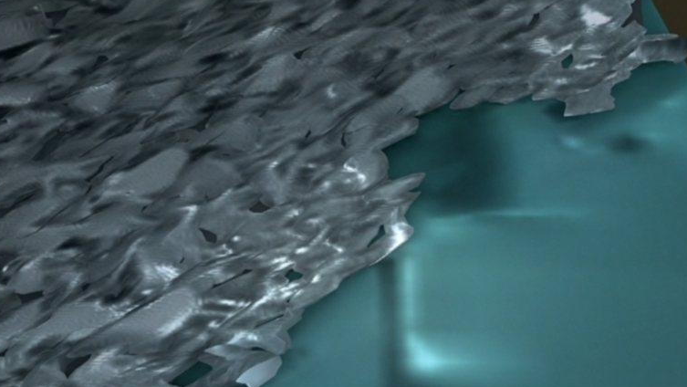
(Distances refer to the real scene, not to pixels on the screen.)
[request] What's the straight distance from the point at (114, 316) over to the point at (168, 260)?
[reply] 3.8 centimetres
[request] I'd like the distance from the camera to the point at (62, 299).
[reply] 42.3 centimetres
[request] How far is the point at (230, 277) to the point at (295, 320)?
[reply] 3.8 centimetres
[request] Which has the lower depth value, the point at (114, 316) or the point at (234, 28)?
[reply] the point at (114, 316)
[request] how far the point at (62, 299) from the point at (338, 172)
[reply] 15.3 centimetres
[request] Which object, the point at (338, 172) or the point at (295, 320), has more distance to the camera?
[reply] the point at (338, 172)
[request] Are the camera and the point at (230, 277) more than 86 centimetres apart? True or false?
[reply] false
